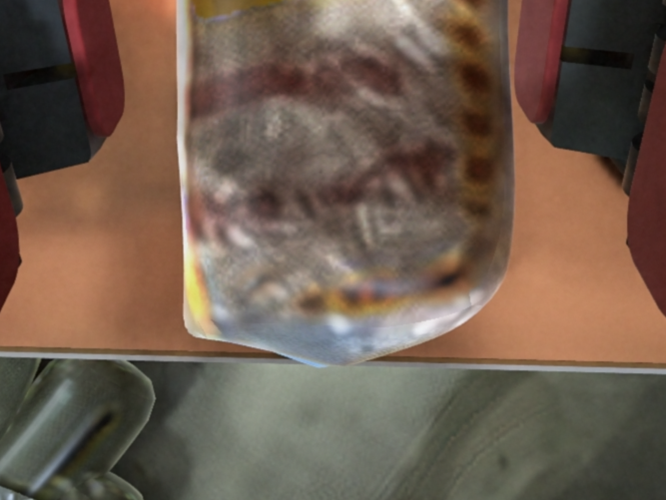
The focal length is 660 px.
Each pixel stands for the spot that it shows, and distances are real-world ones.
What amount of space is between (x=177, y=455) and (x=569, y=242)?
0.292 meters

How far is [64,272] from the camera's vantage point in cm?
24.0

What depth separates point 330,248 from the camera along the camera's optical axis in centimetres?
17.9

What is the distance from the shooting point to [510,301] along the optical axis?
9.37 inches

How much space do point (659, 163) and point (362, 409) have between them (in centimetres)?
36.5

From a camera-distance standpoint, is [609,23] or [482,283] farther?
[482,283]

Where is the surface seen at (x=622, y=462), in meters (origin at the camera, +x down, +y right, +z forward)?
(0.136, 0.185, 0.422)

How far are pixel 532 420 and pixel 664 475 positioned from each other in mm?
87

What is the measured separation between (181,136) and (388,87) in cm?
6.4

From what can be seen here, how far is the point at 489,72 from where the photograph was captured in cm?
18.6

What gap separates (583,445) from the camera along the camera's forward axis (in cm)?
42.5

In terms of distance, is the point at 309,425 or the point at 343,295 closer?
the point at 343,295

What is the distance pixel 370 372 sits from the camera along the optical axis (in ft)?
1.433

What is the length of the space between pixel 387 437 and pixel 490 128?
28.7cm

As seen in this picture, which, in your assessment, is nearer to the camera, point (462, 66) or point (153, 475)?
point (462, 66)

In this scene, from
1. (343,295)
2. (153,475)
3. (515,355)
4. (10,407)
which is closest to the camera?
(343,295)

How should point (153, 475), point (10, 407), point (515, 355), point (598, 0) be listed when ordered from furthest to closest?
point (153, 475), point (10, 407), point (515, 355), point (598, 0)

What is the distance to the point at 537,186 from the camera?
0.821 ft

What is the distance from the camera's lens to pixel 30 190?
249mm

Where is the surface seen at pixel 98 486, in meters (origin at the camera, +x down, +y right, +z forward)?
(0.133, -0.132, 0.368)

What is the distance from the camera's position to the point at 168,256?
9.53 inches

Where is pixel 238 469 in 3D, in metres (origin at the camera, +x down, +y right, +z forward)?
(0.141, -0.061, 0.419)

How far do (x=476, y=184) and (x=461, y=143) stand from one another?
1.2cm
